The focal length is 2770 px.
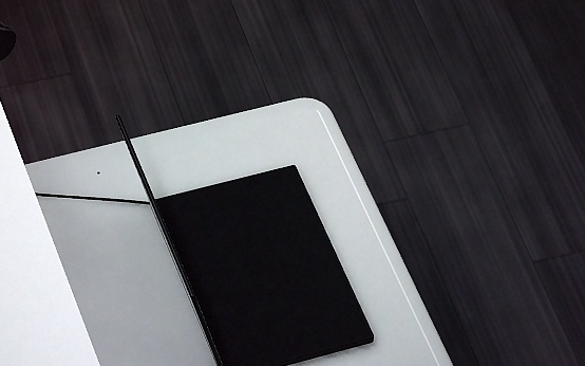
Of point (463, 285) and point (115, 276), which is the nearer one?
point (115, 276)

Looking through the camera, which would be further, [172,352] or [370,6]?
[370,6]

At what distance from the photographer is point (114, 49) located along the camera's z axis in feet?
19.233

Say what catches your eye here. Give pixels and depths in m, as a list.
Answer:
- laptop [256,314]: 4.505 m

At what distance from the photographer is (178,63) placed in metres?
5.846

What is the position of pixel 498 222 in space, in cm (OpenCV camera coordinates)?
(42.0, 8.1, 562.8)

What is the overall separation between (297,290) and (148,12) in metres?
1.527

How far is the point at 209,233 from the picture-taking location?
4605 mm

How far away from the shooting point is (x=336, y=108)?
579.4 centimetres

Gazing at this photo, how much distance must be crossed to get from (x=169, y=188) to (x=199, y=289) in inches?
9.11

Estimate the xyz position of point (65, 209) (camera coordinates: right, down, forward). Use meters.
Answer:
(-0.380, 0.045, 4.645)

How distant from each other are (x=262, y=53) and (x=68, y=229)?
134.2 centimetres

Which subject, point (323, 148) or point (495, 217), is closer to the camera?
point (323, 148)

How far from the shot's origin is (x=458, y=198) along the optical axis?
222.92 inches

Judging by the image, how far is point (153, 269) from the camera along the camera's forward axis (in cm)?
457.7

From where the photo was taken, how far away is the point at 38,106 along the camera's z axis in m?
5.753

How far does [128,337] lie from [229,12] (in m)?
1.589

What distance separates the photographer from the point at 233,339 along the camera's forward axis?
4472 mm
